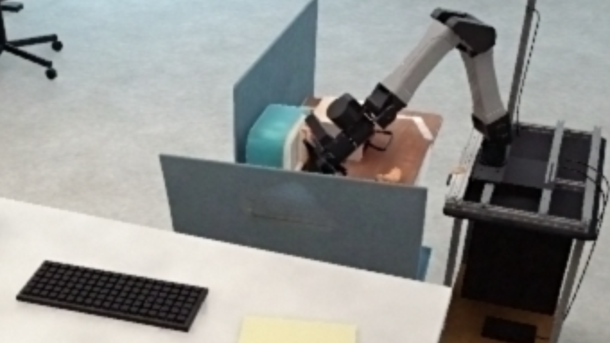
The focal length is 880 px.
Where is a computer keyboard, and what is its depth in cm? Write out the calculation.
Pixel: (151, 299)
Edges: (29, 280), (198, 310)
Size in the image = √((198 - 29)² + (310 - 280)²) = 172 px
Actual size ≈ 35.4 cm
Depth = focal length · actual size / size in the image = 880 · 35.4 / 172 = 181.1 cm
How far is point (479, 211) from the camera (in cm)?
209.1
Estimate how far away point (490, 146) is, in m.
2.151
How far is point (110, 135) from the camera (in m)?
3.864
